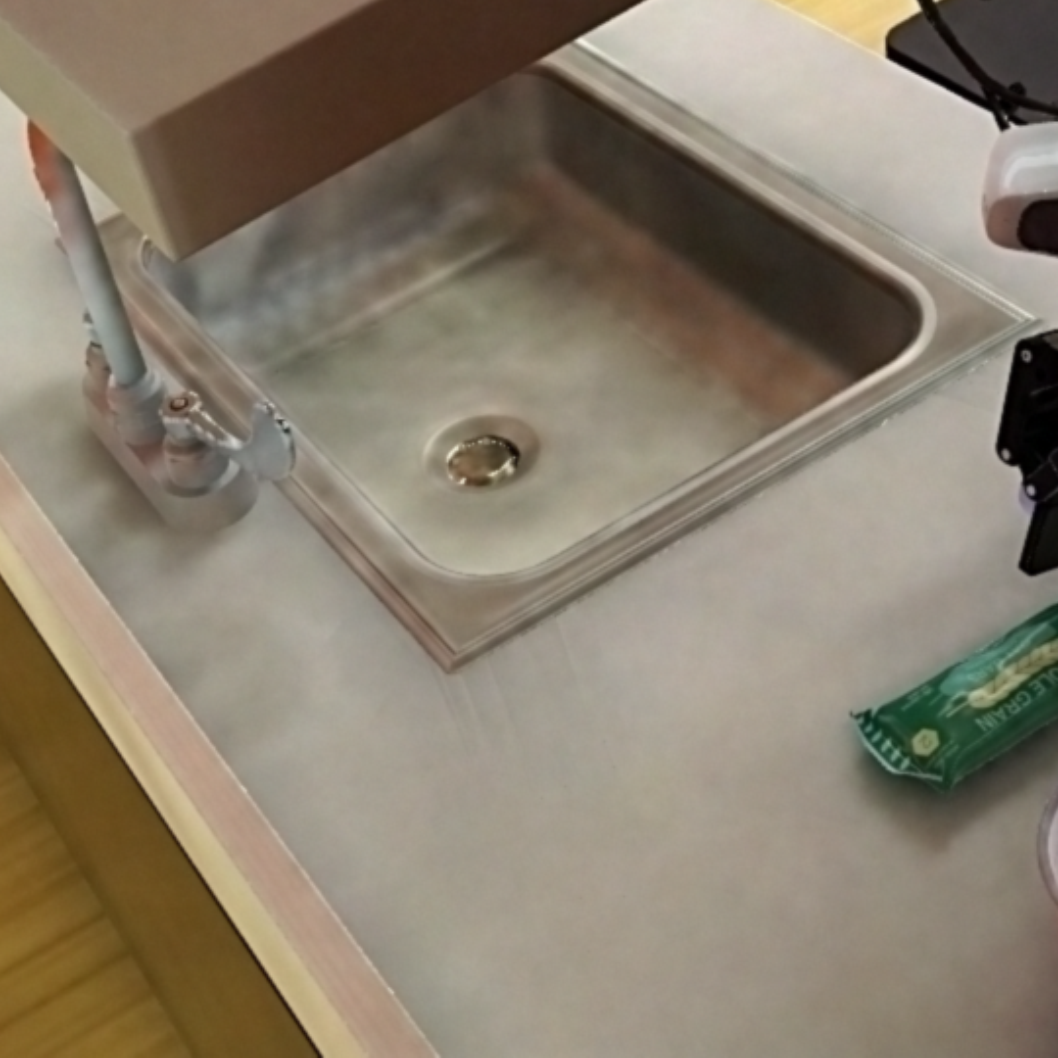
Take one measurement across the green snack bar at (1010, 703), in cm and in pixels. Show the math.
Real size ≈ 4.0 cm
Opposite edges: (981, 650), (1027, 734)
Size in pixels = √((1027 - 981)² + (734 - 650)²) = 96 px
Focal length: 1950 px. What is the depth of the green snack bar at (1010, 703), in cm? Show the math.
Depth = focal length · real size / size in pixels = 1950 · 4.0 / 96 = 81.2 cm
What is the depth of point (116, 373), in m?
1.006
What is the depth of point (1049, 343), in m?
0.801
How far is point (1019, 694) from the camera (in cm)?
79.1
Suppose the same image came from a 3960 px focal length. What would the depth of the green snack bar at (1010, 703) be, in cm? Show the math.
Depth = focal length · real size / size in pixels = 3960 · 4.0 / 96 = 165.0 cm
